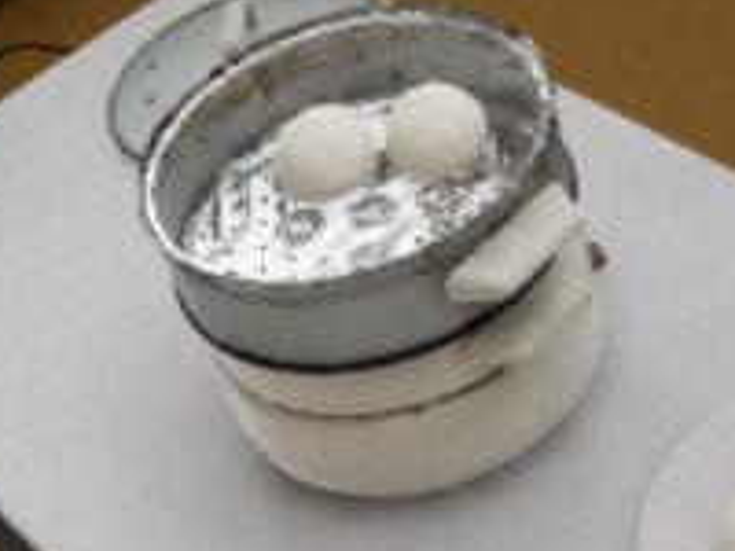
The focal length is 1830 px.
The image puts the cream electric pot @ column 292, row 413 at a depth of 1.26 m.
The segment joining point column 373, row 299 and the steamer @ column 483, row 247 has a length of 0.08 m.
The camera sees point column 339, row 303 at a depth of 1.16 m.
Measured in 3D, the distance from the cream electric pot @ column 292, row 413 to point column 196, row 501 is 0.13 m.
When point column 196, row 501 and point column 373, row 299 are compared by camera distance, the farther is point column 196, row 501.
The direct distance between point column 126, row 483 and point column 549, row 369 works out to 0.34 m.
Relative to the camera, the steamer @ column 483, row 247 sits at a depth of 1.16 m.
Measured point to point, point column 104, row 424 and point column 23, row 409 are 0.08 m apart.
